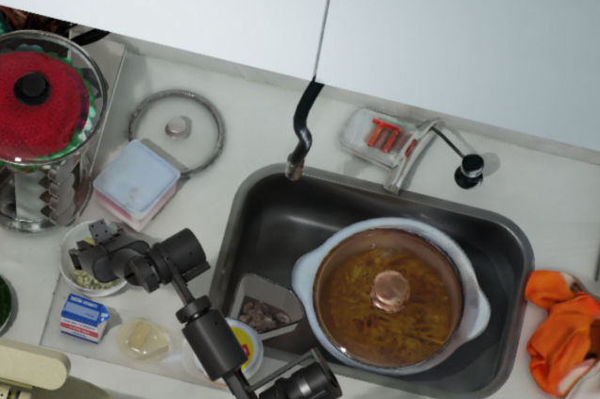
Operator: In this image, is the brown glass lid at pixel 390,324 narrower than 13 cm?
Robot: no
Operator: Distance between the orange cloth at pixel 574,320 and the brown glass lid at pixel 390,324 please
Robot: 30 cm
